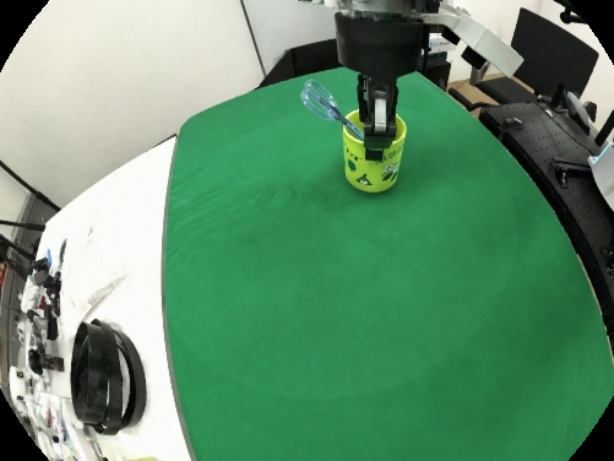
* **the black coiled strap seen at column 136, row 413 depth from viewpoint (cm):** 23.6
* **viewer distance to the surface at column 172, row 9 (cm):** 64.7
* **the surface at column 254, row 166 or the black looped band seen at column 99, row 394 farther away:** surface at column 254, row 166
